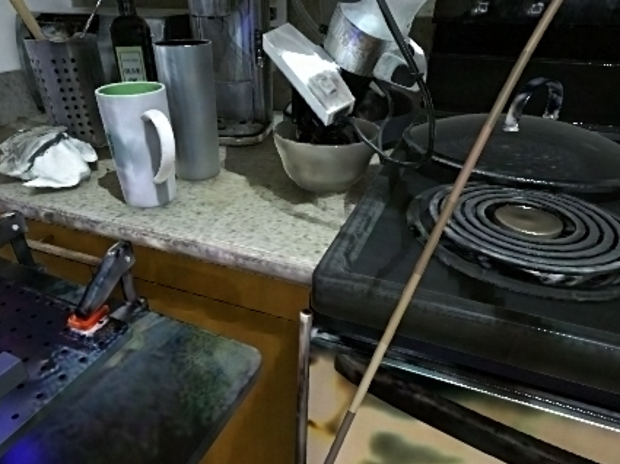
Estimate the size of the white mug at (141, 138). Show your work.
True size ~ 16.5 cm
Opposite edges: (128, 82), (158, 205)
Size in pixels = sqrt((158 - 128)**2 + (205 - 82)**2) = 127 px
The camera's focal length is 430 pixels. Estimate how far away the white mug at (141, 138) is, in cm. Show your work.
Depth = focal length * true size / size in pixels = 430 * 16.5 / 127 = 55.9 cm
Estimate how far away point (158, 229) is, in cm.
54.4
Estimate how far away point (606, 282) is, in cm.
39.3
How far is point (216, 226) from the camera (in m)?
0.547
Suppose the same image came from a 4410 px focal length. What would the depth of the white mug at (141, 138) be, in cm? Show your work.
Depth = focal length * true size / size in pixels = 4410 * 16.5 / 127 = 573.0 cm
